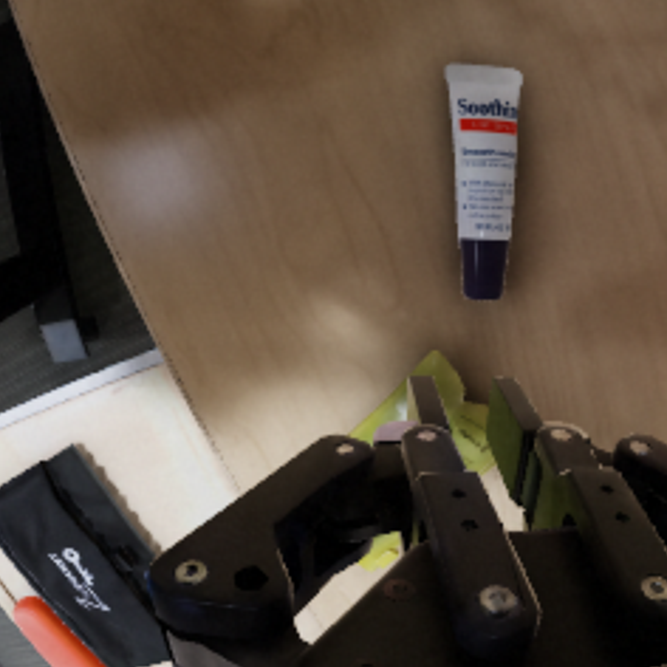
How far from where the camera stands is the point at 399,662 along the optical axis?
0.217 feet

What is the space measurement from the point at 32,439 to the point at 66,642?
0.567 feet

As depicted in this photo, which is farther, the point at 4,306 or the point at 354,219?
the point at 4,306

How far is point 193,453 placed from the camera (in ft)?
1.051

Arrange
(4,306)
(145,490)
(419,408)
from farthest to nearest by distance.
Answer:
(4,306) > (145,490) > (419,408)

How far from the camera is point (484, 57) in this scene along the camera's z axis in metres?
0.184

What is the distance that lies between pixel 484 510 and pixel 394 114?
150 mm

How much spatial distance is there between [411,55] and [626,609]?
183 millimetres

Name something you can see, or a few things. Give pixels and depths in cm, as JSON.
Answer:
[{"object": "black pouch", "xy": [108, 600], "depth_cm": 33.6}, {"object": "white tube", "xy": [493, 193], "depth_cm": 18.4}]

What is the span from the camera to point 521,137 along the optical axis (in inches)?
7.56

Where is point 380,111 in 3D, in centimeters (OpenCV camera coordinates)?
(1.6, -8.0, 19.2)

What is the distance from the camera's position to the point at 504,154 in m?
0.183

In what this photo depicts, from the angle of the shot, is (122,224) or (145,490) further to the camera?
(145,490)

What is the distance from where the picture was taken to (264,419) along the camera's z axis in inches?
9.08

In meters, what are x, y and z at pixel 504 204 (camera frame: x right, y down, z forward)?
(0.057, -0.045, 0.185)

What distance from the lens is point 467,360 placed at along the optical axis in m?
0.219

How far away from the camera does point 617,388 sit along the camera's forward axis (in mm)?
220

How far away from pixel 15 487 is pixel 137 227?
22.0 centimetres
